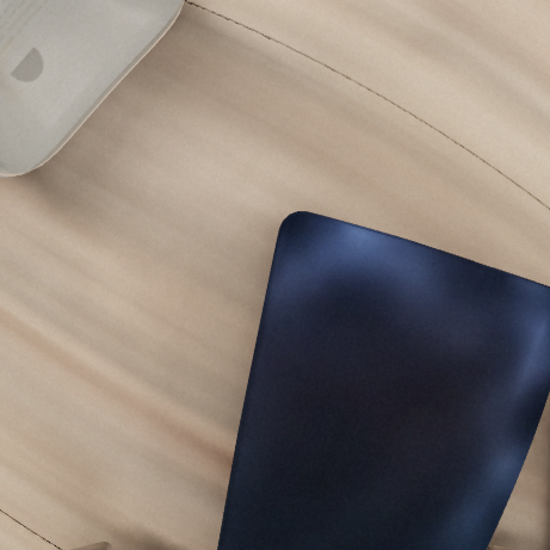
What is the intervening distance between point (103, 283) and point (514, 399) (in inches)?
3.79

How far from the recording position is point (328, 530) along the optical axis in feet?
0.27

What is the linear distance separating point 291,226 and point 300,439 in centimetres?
3.8

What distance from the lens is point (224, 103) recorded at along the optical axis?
10.8 cm

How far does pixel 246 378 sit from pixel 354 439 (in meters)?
0.04

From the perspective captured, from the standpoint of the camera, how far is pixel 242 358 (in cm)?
11.1

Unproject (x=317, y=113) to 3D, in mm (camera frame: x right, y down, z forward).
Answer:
(10, -39, 108)

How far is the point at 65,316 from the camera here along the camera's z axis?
111mm

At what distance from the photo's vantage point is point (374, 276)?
0.261 ft

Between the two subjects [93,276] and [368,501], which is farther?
[93,276]

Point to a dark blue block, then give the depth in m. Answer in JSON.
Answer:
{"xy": [341, 470], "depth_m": 0.081}

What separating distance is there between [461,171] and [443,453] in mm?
67

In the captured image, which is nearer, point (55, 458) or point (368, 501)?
point (368, 501)

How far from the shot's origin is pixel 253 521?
0.269 ft

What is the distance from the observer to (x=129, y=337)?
0.11m

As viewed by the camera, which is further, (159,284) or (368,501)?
(159,284)

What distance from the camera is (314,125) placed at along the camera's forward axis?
10.8 centimetres

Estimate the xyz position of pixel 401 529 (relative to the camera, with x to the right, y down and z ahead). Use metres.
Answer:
(0.025, 0.051, 0.082)
